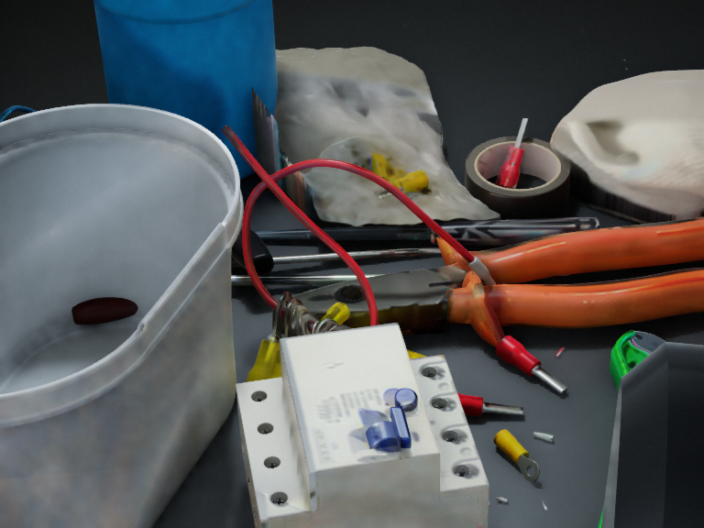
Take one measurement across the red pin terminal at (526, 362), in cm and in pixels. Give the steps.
Real size: about 3.7 cm
Edges: (499, 342), (565, 391)
Apparent size = sqrt((565 - 499)^2 + (391 - 342)^2) = 82 px
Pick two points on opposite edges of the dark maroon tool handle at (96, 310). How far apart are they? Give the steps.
Real size: about 3.0 cm
Edges: (72, 315), (136, 304)
Apparent size = sqrt((136 - 72)^2 + (315 - 304)^2) = 65 px
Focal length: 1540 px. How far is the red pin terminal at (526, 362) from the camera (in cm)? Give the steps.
Distance from the camera = focal length * real size / apparent size = 1540 * 3.7 / 82 = 69.5 cm
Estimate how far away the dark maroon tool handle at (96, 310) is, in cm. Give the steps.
Distance from the camera = focal length * real size / apparent size = 1540 * 3.0 / 65 = 71.1 cm
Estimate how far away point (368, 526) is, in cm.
56.8
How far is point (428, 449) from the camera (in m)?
0.55
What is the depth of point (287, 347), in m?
0.60
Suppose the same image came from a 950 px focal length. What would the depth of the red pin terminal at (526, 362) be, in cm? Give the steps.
Distance from the camera = focal length * real size / apparent size = 950 * 3.7 / 82 = 42.9 cm
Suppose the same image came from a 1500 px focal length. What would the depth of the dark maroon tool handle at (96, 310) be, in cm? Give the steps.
Distance from the camera = focal length * real size / apparent size = 1500 * 3.0 / 65 = 69.2 cm
